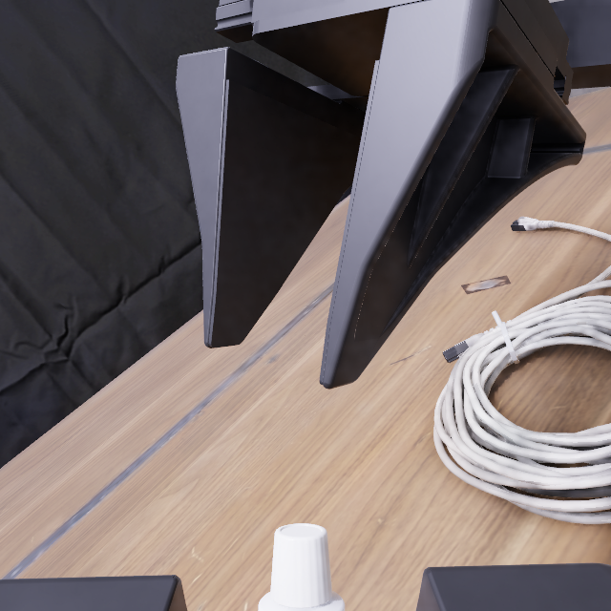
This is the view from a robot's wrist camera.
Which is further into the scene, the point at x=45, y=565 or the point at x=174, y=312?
The point at x=174, y=312
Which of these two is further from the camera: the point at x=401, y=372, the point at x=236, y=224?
The point at x=401, y=372
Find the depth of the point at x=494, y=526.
0.266 metres
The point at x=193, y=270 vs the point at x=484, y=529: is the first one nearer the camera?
No
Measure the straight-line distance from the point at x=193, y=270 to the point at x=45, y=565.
0.551 metres
